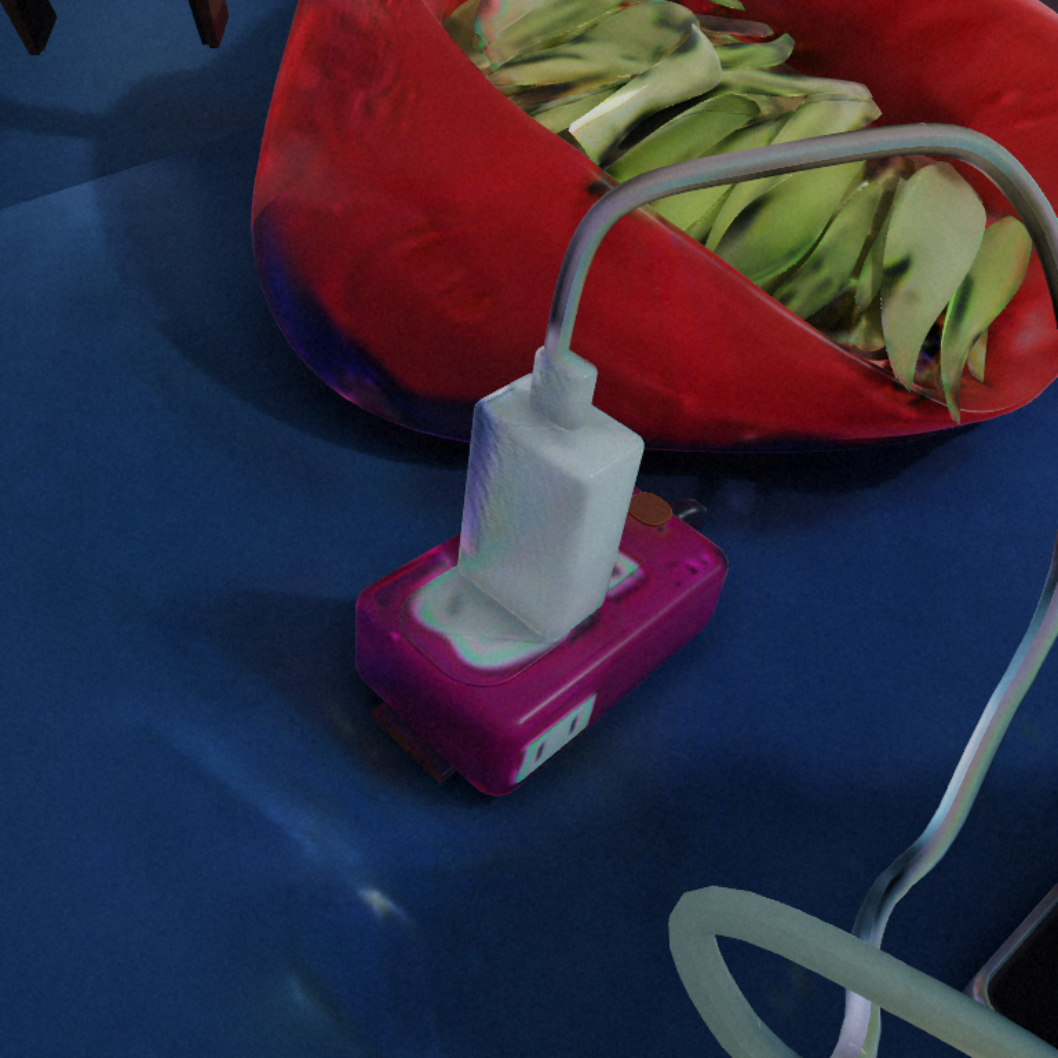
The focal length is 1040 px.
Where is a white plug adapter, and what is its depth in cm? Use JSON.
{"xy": [580, 486], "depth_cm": 23.0}
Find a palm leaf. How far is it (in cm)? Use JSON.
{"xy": [923, 240], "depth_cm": 41.6}
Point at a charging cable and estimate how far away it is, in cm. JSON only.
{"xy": [803, 945], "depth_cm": 12.0}
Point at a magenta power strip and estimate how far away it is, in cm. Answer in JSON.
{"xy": [520, 695], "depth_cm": 25.4}
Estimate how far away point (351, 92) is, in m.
0.36
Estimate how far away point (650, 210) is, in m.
0.34
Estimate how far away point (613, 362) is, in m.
0.35
